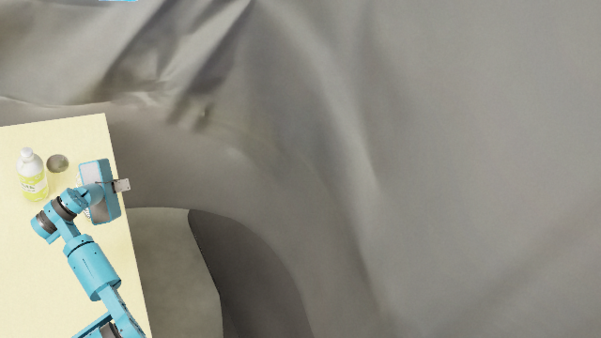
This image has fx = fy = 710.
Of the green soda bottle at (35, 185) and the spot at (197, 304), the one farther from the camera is the spot at (197, 304).
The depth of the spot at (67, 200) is 1.41 meters.
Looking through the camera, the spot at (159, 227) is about 2.69 meters away.
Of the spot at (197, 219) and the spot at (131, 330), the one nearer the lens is the spot at (131, 330).
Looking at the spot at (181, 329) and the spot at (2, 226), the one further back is the spot at (181, 329).
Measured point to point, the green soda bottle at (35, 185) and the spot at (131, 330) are 0.64 meters apart.
